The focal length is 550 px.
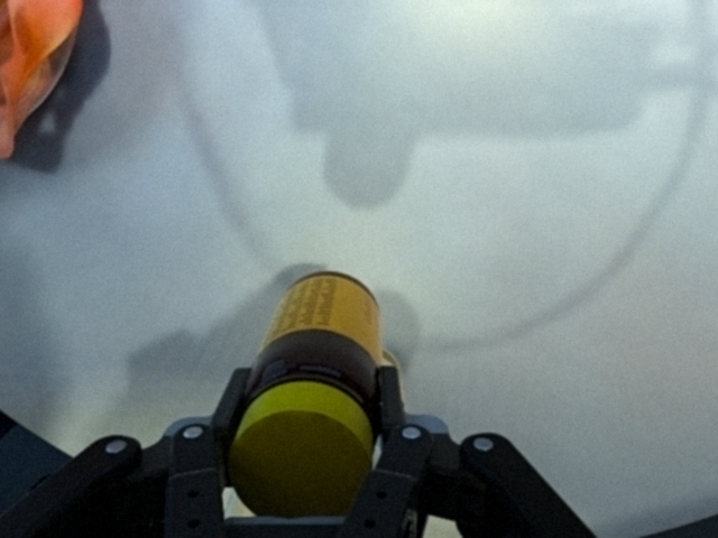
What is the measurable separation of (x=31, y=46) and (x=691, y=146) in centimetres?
34.9

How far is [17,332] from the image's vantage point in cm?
37.7

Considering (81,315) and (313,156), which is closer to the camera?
(313,156)

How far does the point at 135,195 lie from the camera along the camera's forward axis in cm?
34.5

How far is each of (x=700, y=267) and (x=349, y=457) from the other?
0.303m

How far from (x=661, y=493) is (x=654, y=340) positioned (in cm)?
12.8

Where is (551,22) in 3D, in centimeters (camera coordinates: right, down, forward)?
(10.7, -13.7, 30.7)

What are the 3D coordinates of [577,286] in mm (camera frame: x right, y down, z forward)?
(141, 11, 357)

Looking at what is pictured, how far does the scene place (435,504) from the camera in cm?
14.6

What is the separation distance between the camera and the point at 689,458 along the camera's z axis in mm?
397

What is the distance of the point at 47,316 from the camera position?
373mm

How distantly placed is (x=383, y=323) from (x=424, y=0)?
0.196 m

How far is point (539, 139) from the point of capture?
328mm

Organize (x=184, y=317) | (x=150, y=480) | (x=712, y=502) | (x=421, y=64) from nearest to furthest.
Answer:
1. (x=150, y=480)
2. (x=421, y=64)
3. (x=184, y=317)
4. (x=712, y=502)

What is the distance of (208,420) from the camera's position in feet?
0.542

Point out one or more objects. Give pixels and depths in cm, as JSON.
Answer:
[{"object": "dark bottle", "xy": [310, 316], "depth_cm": 19.5}]

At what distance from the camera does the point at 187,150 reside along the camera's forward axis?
0.335m

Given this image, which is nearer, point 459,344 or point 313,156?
point 313,156
